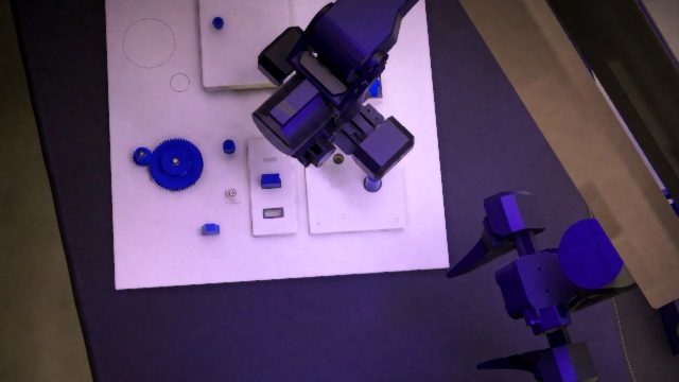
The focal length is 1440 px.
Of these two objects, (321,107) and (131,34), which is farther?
(131,34)

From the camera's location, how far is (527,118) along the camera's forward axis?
171.5 cm

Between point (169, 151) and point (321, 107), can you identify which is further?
point (169, 151)

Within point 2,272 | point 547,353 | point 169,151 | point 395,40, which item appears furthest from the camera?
point 2,272

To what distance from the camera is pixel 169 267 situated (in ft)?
5.417

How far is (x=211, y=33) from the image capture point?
5.598 ft

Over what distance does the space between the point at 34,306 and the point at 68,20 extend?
31.24 inches

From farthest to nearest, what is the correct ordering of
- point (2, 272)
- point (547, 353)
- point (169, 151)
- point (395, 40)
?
point (2, 272) → point (169, 151) → point (395, 40) → point (547, 353)

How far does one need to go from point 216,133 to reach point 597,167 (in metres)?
0.801

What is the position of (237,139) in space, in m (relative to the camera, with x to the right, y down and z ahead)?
(-0.120, -0.060, 1.691)

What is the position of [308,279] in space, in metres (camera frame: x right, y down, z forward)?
(-0.036, 0.102, 1.658)

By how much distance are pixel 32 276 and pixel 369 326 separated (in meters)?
0.933

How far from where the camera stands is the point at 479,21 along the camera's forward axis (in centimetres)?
93.2

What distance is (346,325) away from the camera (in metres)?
1.646

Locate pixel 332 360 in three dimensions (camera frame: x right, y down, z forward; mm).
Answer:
(-8, 192, 1636)

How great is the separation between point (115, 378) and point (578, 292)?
1.991ft

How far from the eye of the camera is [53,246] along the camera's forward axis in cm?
241.6

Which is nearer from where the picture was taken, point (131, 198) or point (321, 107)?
point (321, 107)

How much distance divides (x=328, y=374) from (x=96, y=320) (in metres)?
0.271

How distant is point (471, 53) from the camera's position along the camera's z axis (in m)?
1.731

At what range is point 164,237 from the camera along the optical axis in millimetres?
1660

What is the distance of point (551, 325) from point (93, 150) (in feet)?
2.242

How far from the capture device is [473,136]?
1706 mm
